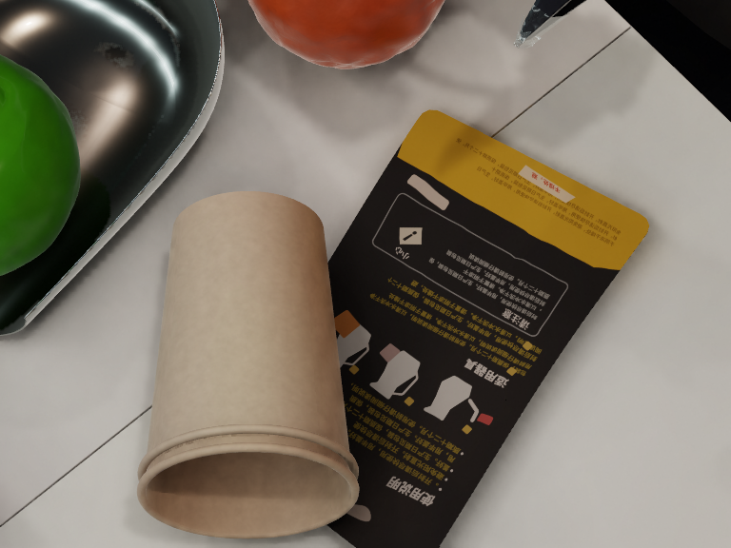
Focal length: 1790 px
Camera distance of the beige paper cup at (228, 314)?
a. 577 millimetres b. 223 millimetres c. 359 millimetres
a.
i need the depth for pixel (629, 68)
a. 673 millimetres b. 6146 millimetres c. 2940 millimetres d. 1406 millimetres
a.
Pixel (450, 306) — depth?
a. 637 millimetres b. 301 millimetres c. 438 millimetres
a.
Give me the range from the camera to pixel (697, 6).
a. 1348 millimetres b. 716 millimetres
a.
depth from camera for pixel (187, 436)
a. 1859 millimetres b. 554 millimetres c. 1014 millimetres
b.
